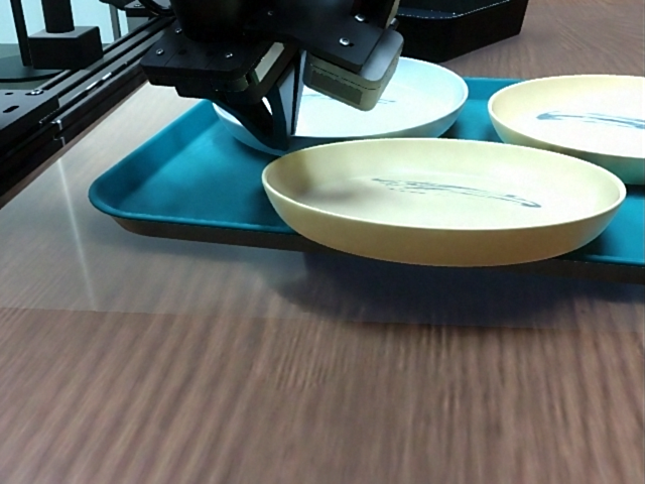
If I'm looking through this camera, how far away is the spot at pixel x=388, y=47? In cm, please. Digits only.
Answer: 40.4
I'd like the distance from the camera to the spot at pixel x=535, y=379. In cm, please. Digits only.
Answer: 31.1
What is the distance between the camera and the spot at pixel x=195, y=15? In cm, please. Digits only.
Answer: 40.9
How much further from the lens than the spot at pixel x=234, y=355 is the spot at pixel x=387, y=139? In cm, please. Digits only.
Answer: 16.0
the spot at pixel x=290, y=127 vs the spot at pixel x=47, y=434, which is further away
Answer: spot at pixel x=290, y=127
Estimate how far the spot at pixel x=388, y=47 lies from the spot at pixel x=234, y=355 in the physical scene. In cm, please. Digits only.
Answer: 18.0
